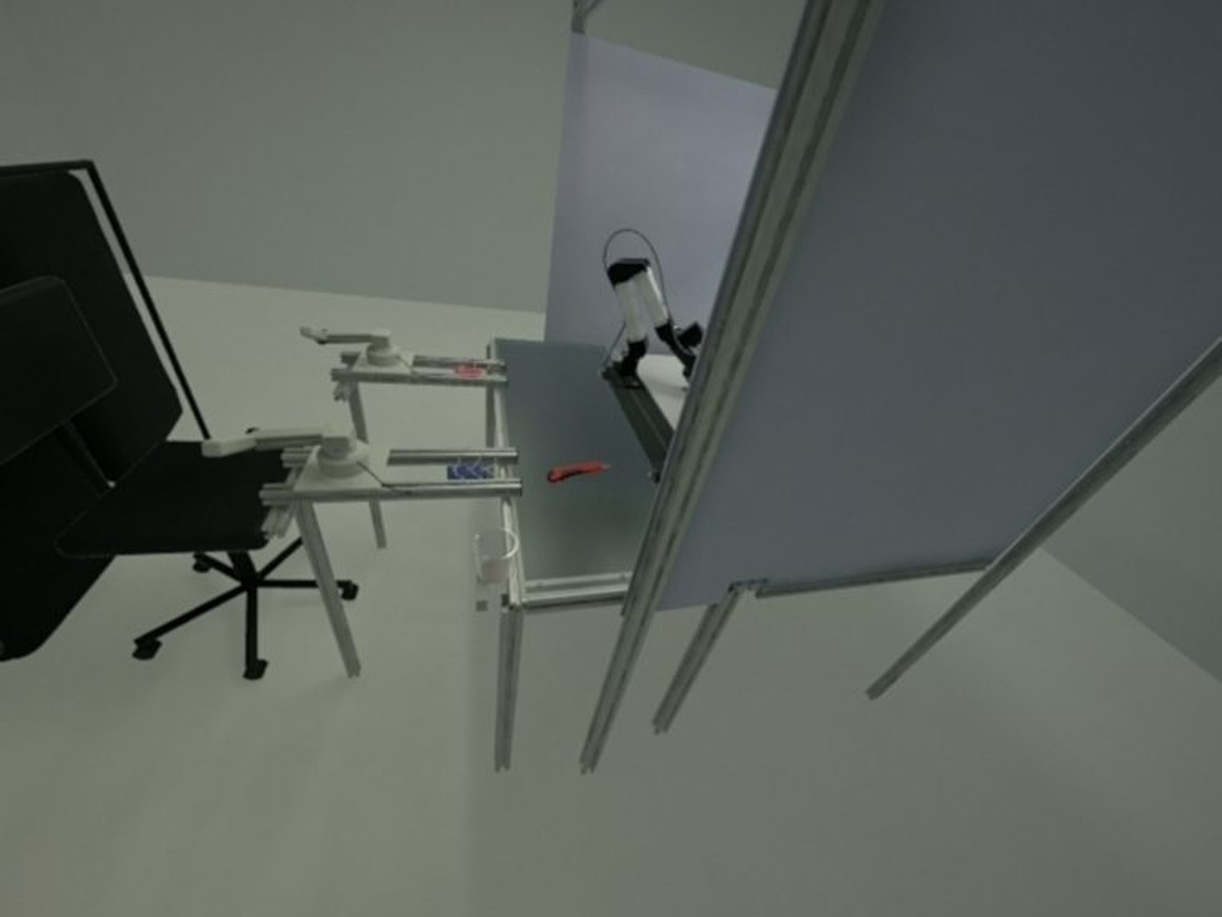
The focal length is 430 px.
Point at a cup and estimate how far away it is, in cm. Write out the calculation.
Pixel: (490, 561)
Endpoints: (494, 527), (494, 584)
Size in the image = 584 - 527 = 57 px
Physical size ≈ 10.0 cm
Distance from the camera = focal length * physical size / size in the image = 430 * 10.0 / 57 = 75.4 cm
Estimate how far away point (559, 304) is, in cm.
168.9
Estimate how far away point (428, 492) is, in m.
0.908
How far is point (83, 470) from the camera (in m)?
1.061
